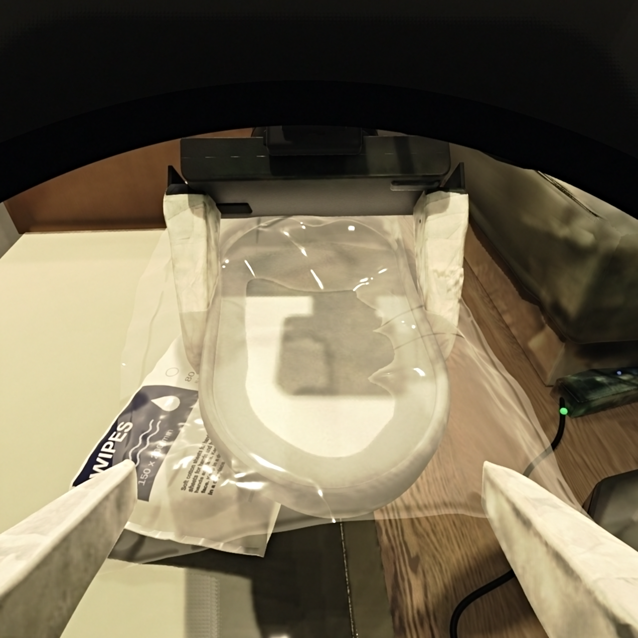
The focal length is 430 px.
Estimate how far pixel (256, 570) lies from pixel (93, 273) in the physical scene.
33.1 centimetres
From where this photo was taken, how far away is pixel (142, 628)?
19.8 centimetres
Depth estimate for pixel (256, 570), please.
21.6 centimetres
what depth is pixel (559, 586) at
8.2 centimetres
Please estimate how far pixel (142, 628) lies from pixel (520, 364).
109.3 centimetres
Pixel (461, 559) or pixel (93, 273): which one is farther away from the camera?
pixel (461, 559)
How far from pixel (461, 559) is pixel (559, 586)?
78.6 centimetres
